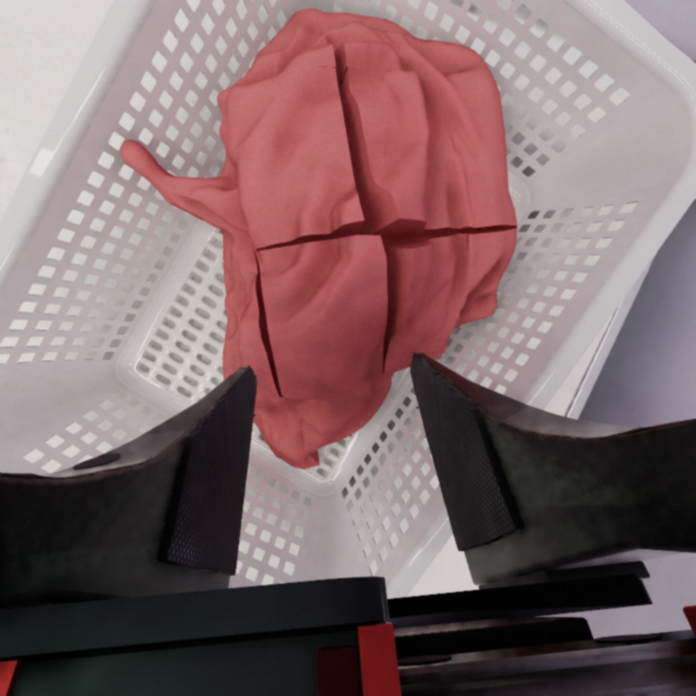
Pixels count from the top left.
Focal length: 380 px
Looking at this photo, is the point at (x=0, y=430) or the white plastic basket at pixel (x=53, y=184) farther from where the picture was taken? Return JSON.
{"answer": "point at (x=0, y=430)"}
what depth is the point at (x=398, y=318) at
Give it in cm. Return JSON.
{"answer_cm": 19.5}
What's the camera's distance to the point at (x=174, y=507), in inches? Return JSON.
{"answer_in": 3.1}
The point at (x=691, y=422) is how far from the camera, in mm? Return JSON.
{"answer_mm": 39}
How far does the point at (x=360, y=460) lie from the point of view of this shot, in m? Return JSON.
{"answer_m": 0.290}
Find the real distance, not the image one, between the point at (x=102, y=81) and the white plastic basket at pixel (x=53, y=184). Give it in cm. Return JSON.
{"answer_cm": 5.0}
